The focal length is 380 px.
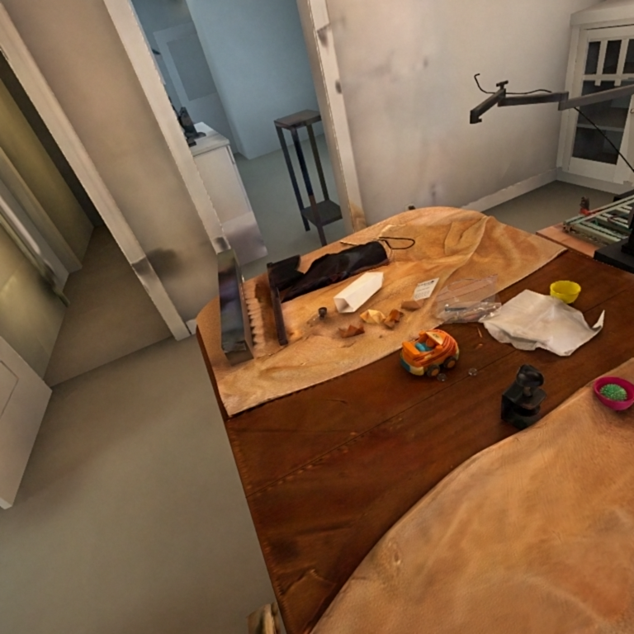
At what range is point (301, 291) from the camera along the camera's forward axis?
3.839 ft

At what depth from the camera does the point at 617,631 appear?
1.471 feet

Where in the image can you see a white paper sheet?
(547, 322)

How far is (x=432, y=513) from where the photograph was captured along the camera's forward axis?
1.864 ft

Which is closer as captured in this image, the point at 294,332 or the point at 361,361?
the point at 361,361

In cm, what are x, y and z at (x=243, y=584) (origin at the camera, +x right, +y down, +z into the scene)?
(-24.3, 88.8, 127.8)

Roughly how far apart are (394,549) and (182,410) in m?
1.666

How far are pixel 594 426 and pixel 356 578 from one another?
0.456 m

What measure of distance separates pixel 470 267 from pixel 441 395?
0.456m

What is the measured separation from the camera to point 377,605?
522 mm

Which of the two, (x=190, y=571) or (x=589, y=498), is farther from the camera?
(x=190, y=571)

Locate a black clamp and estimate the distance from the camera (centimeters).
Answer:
(524, 394), 64.4 centimeters

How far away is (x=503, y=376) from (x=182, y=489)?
1405mm

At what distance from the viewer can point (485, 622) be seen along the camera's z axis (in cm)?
48.3

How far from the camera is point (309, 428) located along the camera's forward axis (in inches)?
31.10

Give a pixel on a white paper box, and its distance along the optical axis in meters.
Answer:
[365, 285], 1.023 meters

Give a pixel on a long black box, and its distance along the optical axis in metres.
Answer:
(238,353), 0.971 metres

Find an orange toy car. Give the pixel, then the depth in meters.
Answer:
(436, 343), 0.815 meters

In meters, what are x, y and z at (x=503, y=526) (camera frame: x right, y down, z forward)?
(0.273, 0.305, 0.560)

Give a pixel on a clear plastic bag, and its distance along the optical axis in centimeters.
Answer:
(467, 305), 91.4 centimeters

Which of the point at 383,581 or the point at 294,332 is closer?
the point at 383,581

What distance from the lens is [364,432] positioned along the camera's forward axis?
749 mm

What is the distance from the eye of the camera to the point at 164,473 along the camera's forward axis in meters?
1.710
